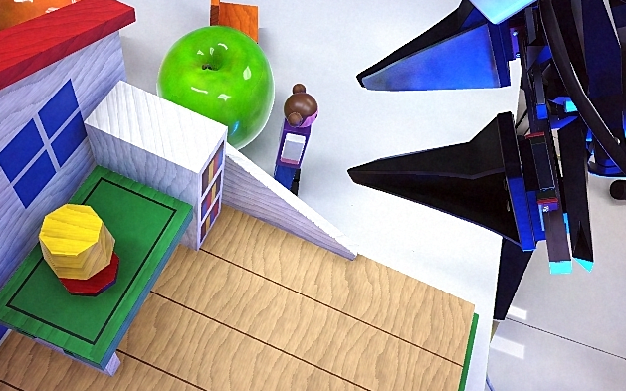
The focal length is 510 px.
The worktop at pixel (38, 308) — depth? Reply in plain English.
Approximately 18.9 centimetres.

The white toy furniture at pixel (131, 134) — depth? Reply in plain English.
Approximately 20.1 centimetres.

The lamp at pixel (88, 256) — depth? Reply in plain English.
Approximately 16.9 centimetres.

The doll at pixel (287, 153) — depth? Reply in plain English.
Approximately 29.9 centimetres.

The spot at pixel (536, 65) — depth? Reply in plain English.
Approximately 20.9 centimetres.

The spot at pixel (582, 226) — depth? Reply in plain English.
Approximately 17.9 centimetres.

